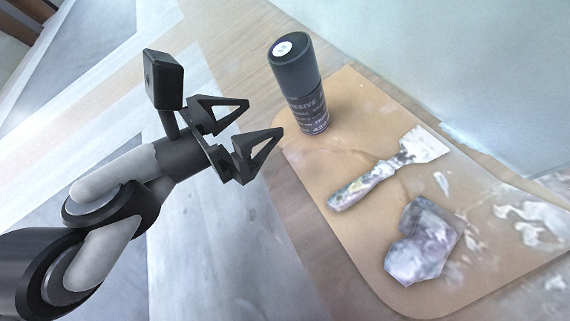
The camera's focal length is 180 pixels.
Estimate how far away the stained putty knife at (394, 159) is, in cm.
27.9
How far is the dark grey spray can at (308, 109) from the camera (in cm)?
30.3
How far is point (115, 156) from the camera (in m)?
0.59
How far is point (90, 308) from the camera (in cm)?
37.8
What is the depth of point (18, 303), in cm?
11.4
